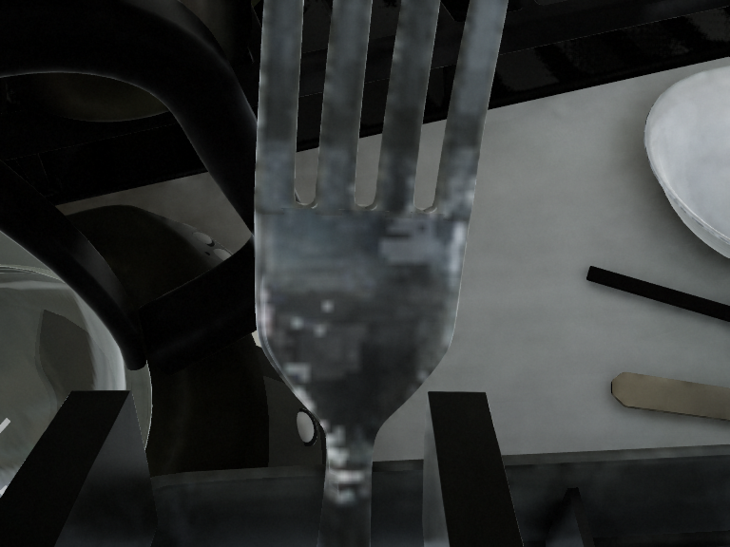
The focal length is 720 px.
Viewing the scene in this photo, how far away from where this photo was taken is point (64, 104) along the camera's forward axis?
32.7cm

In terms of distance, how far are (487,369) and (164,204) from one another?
17.9 centimetres

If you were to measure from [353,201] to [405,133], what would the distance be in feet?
0.036

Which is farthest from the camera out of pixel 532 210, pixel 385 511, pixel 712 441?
pixel 532 210

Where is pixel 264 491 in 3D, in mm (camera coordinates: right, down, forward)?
(-17, 36, 119)

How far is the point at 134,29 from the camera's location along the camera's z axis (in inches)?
5.70

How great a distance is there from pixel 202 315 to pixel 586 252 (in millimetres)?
193

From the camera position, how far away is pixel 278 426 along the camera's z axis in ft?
0.804

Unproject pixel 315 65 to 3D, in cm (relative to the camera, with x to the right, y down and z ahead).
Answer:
(-2.6, -10.7, 36.9)

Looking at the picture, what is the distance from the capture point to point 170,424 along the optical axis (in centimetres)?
24.4

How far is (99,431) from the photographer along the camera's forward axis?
0.075 m

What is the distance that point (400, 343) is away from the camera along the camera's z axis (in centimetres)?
9.4

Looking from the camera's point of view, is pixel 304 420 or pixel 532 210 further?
pixel 532 210

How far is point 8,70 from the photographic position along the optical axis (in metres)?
0.141

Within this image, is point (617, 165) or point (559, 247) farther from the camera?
point (617, 165)

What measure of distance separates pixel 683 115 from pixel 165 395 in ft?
0.930

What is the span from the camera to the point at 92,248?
0.208 m
